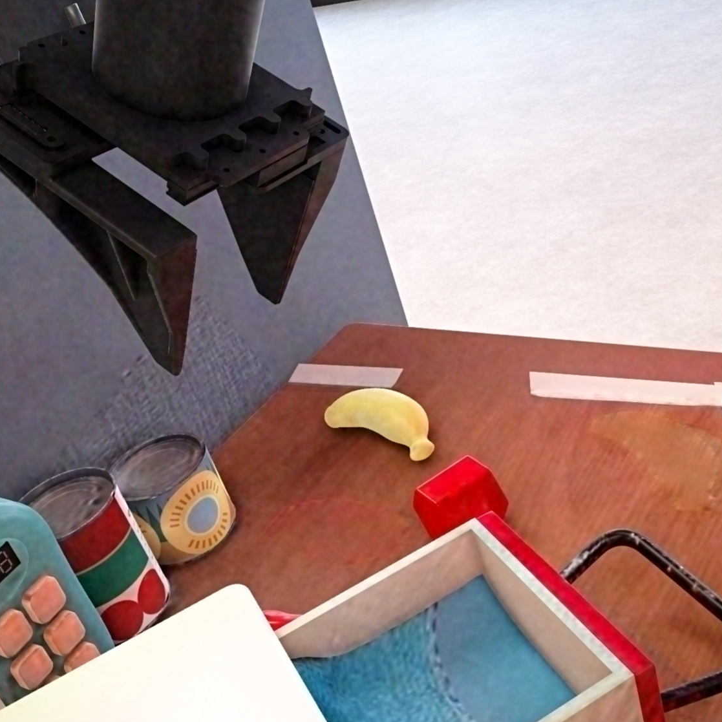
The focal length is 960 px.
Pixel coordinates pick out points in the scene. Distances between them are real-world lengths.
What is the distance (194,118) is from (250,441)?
374 millimetres

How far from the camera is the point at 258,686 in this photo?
0.36 meters

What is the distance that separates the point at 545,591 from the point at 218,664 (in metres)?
0.13

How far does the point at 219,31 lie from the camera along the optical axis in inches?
12.63

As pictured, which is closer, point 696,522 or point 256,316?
point 696,522

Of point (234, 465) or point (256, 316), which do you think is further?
point (256, 316)

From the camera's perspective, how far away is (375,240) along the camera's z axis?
2.747ft

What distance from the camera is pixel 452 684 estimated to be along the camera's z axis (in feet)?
1.32

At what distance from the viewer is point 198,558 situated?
1.944 ft

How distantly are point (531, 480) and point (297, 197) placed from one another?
0.820 ft

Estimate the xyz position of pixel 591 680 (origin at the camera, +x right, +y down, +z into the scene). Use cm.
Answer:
(8.7, 12.1, 36.3)

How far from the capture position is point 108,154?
604mm

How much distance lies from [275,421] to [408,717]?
0.33 metres

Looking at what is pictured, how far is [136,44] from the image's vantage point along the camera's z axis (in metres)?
0.32

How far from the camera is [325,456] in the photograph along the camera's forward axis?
646mm

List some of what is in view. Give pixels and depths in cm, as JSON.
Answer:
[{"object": "yellow banana", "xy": [412, 426], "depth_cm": 61.3}]

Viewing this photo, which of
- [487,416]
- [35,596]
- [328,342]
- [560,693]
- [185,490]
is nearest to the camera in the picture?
[560,693]

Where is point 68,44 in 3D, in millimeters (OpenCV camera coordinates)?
(-108, -118, 357)
